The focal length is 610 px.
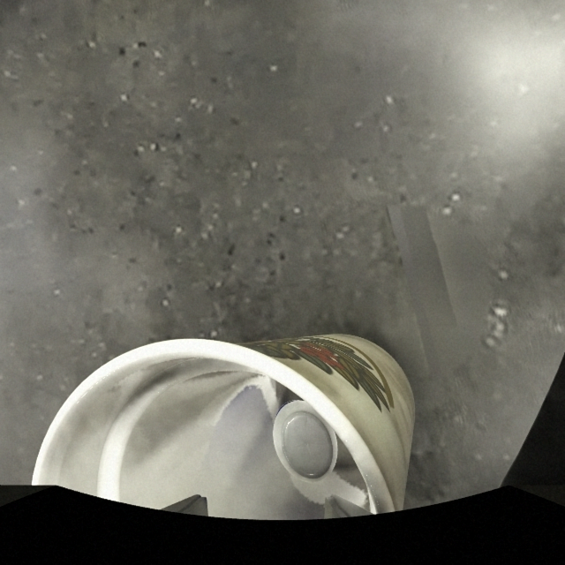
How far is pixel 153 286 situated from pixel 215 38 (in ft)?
0.406

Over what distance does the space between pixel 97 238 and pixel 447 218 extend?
0.571 feet

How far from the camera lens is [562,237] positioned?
9.70 inches

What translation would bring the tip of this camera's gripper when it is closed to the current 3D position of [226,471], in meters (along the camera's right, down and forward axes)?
(-0.017, 0.019, 0.089)

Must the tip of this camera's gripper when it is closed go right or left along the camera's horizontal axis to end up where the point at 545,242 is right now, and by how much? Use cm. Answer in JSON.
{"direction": "right", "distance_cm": 11.0}

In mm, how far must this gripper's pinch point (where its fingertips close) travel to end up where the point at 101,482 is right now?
59

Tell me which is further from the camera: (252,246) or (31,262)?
(31,262)

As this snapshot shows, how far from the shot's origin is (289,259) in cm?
28.3

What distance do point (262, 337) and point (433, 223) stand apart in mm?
93

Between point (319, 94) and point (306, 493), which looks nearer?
point (306, 493)

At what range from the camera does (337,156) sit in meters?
0.275

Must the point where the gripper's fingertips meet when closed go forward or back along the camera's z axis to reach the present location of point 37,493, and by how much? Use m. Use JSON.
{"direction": "back", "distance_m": 0.115}

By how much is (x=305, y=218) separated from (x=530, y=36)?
0.119 meters

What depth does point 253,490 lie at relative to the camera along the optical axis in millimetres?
227

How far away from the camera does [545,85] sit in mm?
247

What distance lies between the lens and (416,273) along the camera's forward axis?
0.265 meters

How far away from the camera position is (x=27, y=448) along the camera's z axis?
33.1 cm

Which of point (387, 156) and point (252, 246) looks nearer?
point (387, 156)

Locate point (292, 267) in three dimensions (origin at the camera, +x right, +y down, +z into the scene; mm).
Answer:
(5, -7, 282)

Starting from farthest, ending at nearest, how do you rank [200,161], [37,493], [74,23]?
[74,23] → [200,161] → [37,493]

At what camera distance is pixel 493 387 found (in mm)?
256

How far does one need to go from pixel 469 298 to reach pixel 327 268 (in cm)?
6.3

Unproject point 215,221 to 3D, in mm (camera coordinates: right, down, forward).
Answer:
(-32, -29, 294)

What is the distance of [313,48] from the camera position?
0.910 feet

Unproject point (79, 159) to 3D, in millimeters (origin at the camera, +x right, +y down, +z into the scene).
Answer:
(-105, -64, 318)

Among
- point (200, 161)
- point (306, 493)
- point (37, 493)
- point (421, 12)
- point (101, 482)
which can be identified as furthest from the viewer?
point (200, 161)

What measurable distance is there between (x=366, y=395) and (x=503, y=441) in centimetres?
11.7
